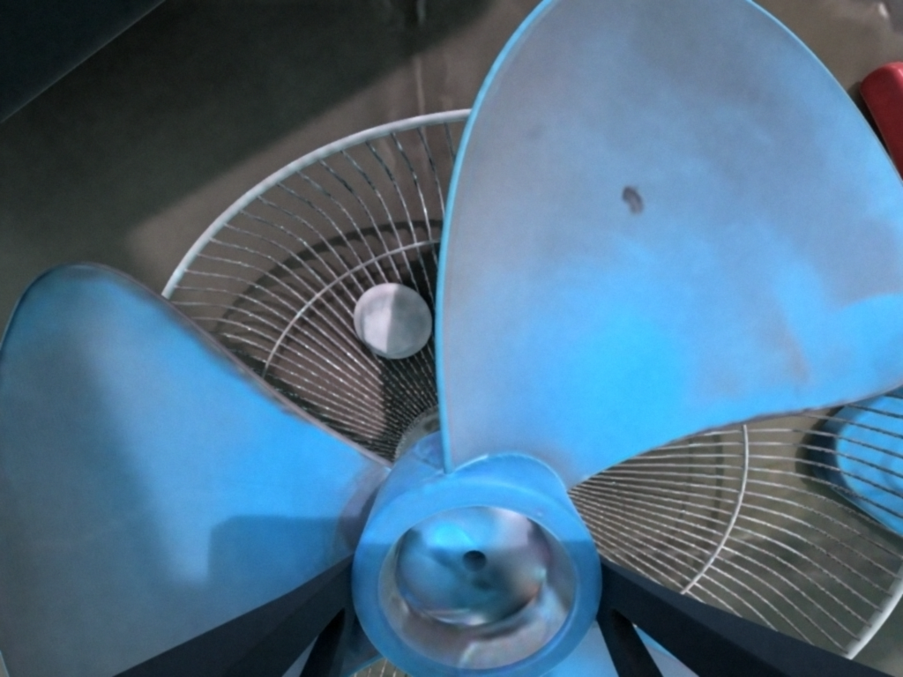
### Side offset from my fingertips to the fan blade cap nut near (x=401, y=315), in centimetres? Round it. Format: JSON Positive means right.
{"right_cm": -4}

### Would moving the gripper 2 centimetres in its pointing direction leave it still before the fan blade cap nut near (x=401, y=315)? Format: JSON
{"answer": true}

